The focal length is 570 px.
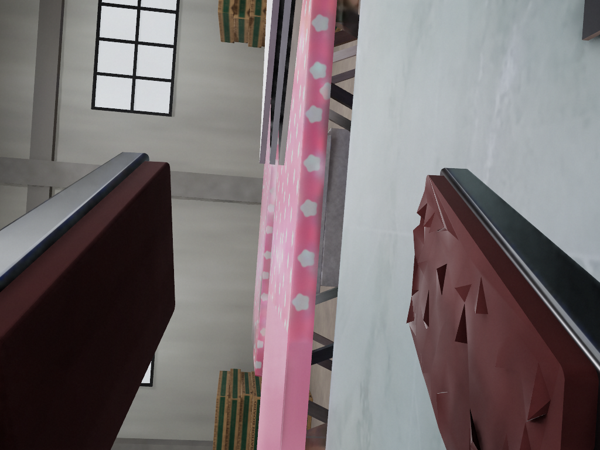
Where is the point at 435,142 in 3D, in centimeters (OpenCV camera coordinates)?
(14.4, -8.8, 60.6)

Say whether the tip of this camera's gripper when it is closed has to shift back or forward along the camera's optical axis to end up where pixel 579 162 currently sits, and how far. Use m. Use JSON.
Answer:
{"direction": "forward", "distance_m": 0.268}

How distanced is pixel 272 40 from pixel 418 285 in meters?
0.07

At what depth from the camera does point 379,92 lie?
87.9 centimetres

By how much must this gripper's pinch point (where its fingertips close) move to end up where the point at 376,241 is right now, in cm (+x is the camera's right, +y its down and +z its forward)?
(11.2, 2.2, 75.2)

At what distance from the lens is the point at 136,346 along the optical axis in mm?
61

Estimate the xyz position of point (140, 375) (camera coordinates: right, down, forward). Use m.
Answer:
(-0.018, 0.017, 0.063)

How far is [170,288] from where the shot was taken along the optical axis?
0.08 meters

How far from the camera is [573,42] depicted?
1.182 feet

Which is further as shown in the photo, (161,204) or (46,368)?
(161,204)

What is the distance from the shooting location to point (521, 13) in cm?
43.3

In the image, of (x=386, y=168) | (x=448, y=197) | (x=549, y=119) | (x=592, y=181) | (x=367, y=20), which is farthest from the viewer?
(x=367, y=20)

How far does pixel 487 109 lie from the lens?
48.1 cm

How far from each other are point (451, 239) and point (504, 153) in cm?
41.7

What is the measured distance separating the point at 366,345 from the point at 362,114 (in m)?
0.40

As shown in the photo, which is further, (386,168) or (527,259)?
(386,168)

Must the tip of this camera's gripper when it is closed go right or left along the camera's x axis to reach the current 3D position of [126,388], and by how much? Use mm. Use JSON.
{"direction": "left", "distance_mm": 16}

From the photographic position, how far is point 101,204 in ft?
0.18

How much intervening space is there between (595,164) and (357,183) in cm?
67.2

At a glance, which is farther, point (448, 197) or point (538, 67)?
point (538, 67)

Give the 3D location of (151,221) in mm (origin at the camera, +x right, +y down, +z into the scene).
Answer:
(-17, 0, 64)

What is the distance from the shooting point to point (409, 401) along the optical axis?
0.63 meters

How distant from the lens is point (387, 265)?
0.76 m

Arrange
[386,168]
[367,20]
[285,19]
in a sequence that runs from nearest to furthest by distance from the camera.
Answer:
[285,19], [386,168], [367,20]

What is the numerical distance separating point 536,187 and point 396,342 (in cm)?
34.6

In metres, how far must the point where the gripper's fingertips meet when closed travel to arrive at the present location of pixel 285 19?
0.06

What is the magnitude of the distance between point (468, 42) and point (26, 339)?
1.828 ft
